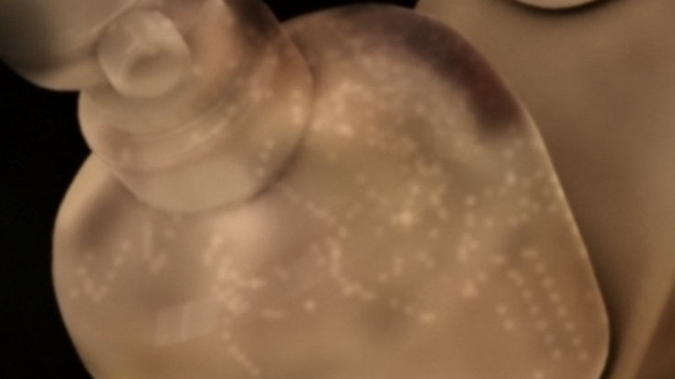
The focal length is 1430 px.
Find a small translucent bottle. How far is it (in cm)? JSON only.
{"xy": [246, 270], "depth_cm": 22.3}
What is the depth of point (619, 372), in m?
0.293
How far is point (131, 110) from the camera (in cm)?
20.9
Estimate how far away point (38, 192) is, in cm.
34.8
